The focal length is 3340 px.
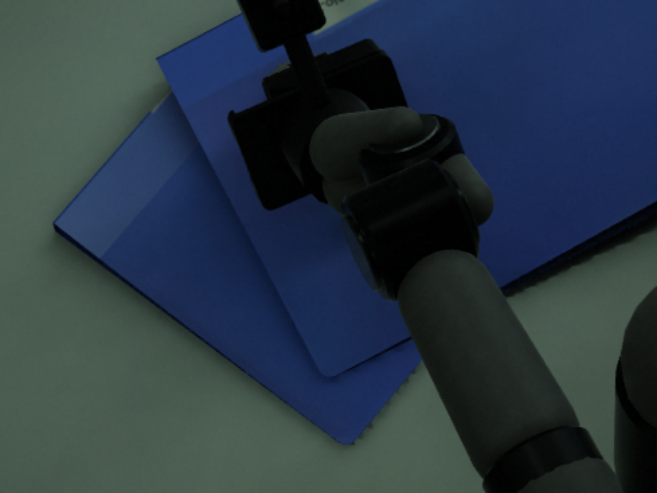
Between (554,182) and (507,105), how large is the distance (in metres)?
0.06

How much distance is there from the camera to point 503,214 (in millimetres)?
2034

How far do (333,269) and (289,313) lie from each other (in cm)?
3.8

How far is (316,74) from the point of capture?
1929mm

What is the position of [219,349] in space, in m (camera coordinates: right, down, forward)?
(-0.066, 0.063, 2.028)

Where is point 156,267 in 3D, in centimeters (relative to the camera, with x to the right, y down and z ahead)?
(-10.5, 1.3, 204.7)

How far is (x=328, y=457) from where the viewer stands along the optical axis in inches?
78.92

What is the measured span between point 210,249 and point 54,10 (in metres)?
0.20

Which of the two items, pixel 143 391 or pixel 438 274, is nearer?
pixel 438 274

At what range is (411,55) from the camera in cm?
205.9

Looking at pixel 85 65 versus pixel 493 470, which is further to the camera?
pixel 85 65

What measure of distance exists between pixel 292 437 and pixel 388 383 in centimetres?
6.7

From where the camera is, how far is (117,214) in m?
2.06

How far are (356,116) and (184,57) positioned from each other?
0.712 feet

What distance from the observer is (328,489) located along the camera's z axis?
2.00 meters

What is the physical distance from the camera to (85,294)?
2.06 m

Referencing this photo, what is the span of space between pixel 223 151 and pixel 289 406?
0.17 metres

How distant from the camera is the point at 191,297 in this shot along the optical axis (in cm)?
204.0

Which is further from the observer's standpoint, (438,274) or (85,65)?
(85,65)

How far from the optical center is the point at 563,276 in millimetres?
2035

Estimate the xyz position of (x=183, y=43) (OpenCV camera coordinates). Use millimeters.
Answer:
(-92, -129, 2115)
